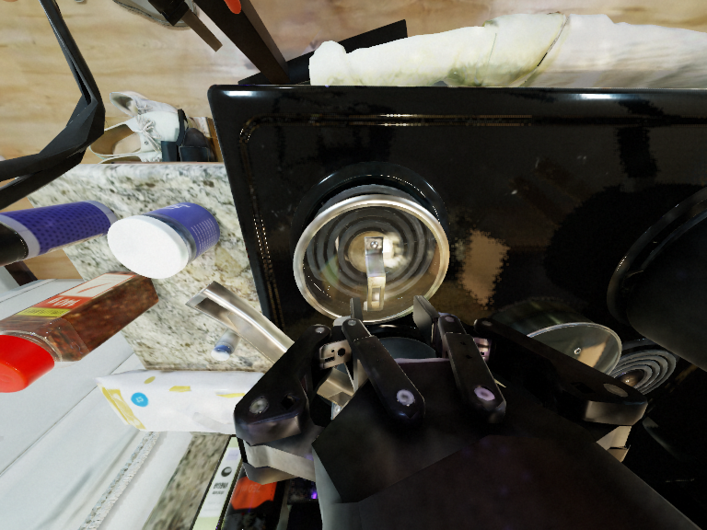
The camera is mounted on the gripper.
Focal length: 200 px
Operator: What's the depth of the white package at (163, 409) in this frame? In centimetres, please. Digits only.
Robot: 36.8
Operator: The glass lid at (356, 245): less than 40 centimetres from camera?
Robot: Yes.
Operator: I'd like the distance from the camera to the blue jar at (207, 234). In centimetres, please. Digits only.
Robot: 25.1
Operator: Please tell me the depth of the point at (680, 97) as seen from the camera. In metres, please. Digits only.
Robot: 0.184
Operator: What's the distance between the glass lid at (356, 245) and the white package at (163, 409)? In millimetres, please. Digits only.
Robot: 473
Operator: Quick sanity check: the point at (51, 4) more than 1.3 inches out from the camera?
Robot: Yes.
